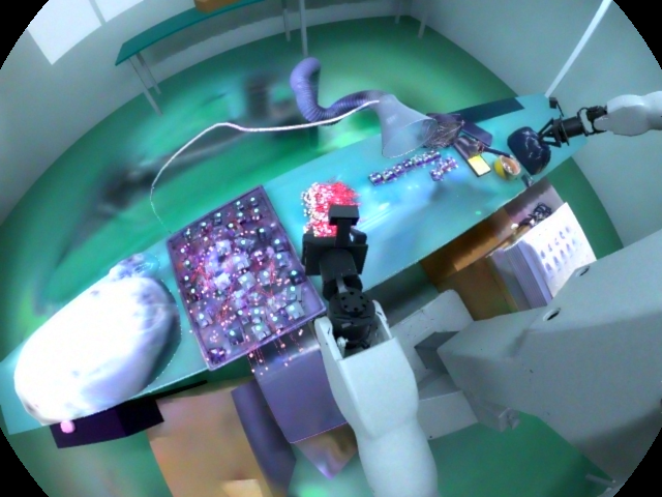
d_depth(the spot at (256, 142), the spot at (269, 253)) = 102.9 centimetres.
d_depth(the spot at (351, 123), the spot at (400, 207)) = 103.2 centimetres.
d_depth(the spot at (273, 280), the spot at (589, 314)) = 40.5 centimetres.
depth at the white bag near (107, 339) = 44.6 centimetres.
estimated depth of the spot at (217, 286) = 57.2 centimetres.
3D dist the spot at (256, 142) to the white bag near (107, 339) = 154.1 centimetres.
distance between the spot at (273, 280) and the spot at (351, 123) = 149.8 centimetres.
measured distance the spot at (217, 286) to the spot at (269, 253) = 15.1 centimetres.
